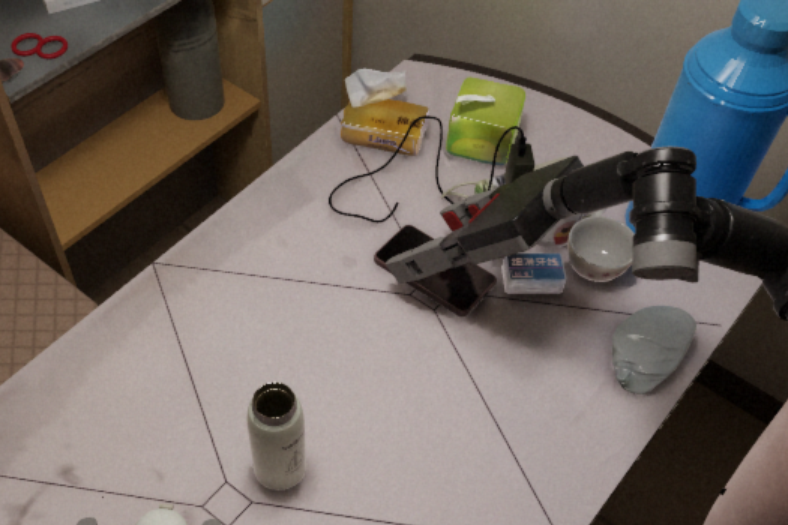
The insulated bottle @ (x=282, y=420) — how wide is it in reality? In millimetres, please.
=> Approximately 63 mm.
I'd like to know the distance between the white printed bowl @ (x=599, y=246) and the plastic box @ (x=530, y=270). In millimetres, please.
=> That's roughly 131 mm.
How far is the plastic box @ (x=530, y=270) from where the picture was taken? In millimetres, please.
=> About 1264 mm from the camera.
